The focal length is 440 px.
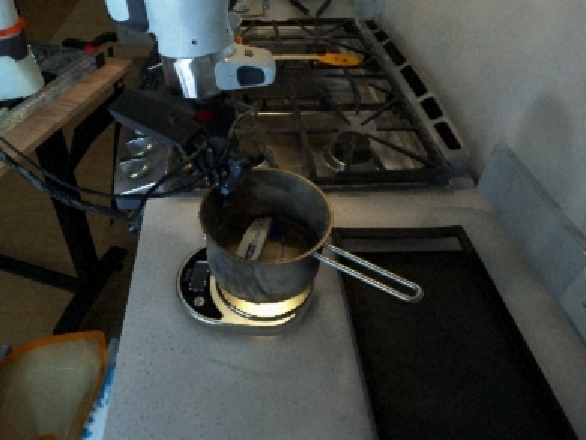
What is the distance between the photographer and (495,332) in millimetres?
645

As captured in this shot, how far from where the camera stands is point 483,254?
76.7 centimetres

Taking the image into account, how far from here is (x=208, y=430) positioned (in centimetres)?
54.0

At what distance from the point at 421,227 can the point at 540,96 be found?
28.0 cm

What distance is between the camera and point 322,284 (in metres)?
0.70

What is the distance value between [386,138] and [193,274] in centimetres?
59.1

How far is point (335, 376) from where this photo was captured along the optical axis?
601 millimetres

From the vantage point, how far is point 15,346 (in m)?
1.50

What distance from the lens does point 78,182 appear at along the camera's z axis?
2.08 meters

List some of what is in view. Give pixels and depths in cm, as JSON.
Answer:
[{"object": "steel pot", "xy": [305, 247], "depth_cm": 66.3}, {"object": "orange edged beige sheet", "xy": [8, 439], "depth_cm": 108.2}]

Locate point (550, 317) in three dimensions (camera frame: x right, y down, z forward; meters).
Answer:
(0.364, 0.132, 0.695)

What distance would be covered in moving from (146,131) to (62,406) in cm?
104.8

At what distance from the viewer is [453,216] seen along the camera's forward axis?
2.700 ft

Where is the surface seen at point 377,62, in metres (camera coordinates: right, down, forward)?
(0.220, -0.428, 1.146)

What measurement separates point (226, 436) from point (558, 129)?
0.64m
